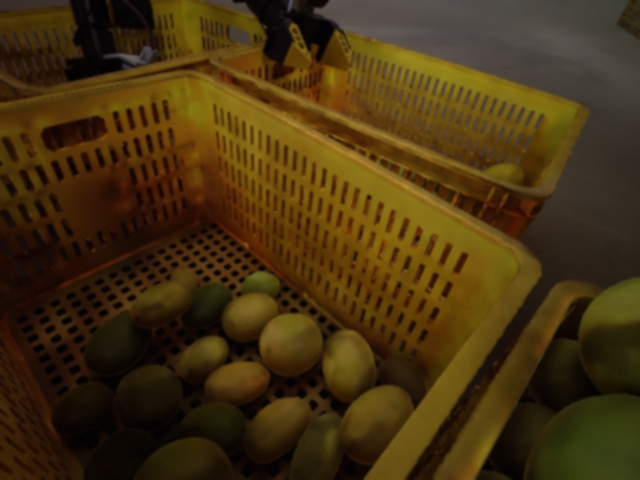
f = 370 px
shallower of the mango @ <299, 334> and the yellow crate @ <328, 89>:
The mango.
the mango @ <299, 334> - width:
7.2 centimetres.
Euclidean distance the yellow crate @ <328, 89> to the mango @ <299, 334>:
58.9 centimetres.
